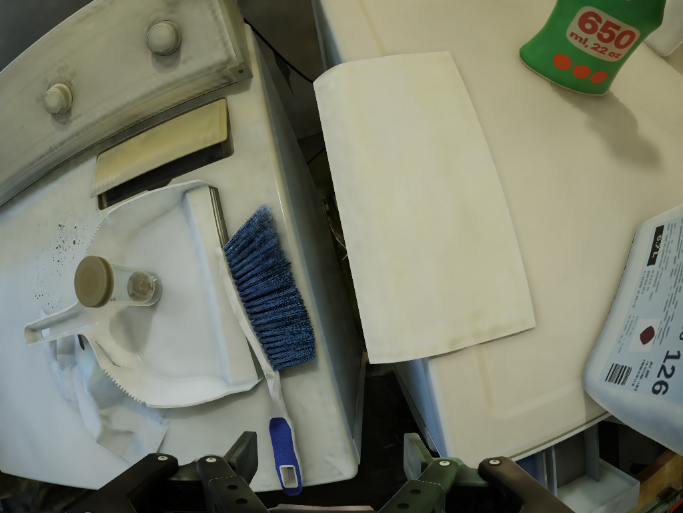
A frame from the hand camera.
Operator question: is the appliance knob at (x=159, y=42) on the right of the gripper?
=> No
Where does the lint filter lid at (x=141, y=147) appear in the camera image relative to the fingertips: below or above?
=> The lint filter lid at (x=141, y=147) appears above the fingertips in the camera image.
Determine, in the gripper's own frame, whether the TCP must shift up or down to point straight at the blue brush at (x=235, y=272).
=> In the gripper's frame, the vertical direction toward the blue brush at (x=235, y=272) is up.
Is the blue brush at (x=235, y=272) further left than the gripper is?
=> Yes
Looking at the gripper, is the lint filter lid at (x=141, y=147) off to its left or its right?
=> From what I can see, left.
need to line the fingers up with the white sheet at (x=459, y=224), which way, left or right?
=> Right.
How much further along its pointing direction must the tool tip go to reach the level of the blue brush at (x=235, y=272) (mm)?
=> 171 millimeters ahead.
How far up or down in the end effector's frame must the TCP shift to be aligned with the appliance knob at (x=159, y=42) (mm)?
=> For the arm to point straight at the appliance knob at (x=159, y=42), its up/down shift in the end effector's frame is 370 millimeters up.
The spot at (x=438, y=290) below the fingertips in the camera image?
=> No.
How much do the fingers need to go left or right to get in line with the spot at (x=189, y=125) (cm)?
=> 19.1 centimeters to the left to line up with the spot at (x=189, y=125).
